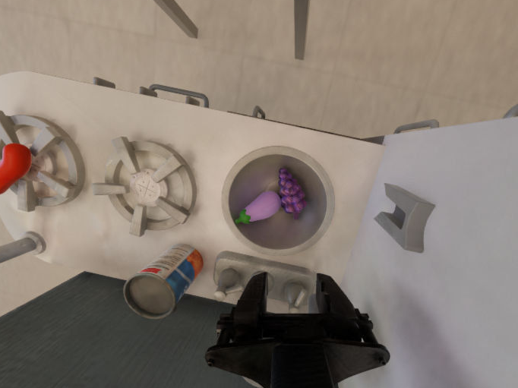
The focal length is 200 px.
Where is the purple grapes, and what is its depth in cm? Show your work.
Location: (292, 197)
Opposite edges: (289, 173), (296, 220)
Size in the image = √((296 - 289)² + (220 - 173)²) = 48 px
True size ≈ 7.8 cm
Distance = focal length × true size / size in the image = 200 × 7.8 / 48 = 32.5 cm
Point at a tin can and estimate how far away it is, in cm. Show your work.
Location: (159, 286)
Opposite edges: (151, 262), (179, 299)
Size in the image = √((179 - 151)² + (299 - 262)²) = 46 px
True size ≈ 6.2 cm
Distance = focal length × true size / size in the image = 200 × 6.2 / 46 = 27.0 cm
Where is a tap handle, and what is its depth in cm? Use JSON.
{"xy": [225, 276], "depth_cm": 28.8}
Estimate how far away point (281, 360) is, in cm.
10.1
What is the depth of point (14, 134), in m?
0.276
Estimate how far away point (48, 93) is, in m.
0.276
